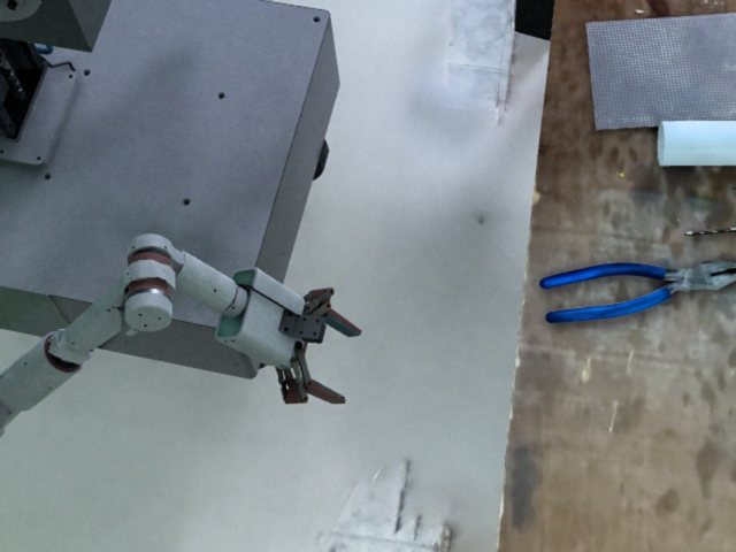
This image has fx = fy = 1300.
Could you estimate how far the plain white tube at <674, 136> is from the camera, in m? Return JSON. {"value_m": 1.37}
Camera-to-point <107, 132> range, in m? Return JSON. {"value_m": 1.97}
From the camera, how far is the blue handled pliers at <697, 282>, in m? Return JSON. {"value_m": 1.33}
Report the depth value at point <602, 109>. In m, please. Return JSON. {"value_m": 1.44}
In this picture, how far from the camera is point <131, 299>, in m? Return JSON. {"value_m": 1.29}
